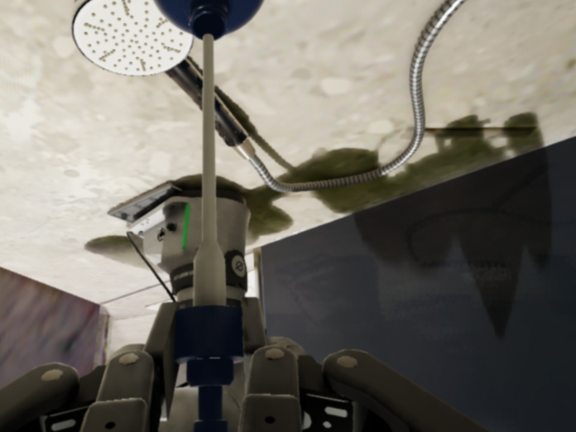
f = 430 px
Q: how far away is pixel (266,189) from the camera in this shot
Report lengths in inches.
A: About 29.1 in from the camera.
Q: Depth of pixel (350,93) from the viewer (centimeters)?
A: 53.0 cm or so.
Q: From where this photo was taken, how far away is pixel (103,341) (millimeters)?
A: About 1444 mm.
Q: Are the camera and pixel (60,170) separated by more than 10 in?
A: yes
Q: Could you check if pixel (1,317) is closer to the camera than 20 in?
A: no
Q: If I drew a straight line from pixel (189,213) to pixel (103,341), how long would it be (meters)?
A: Somewhere around 1.013 m.
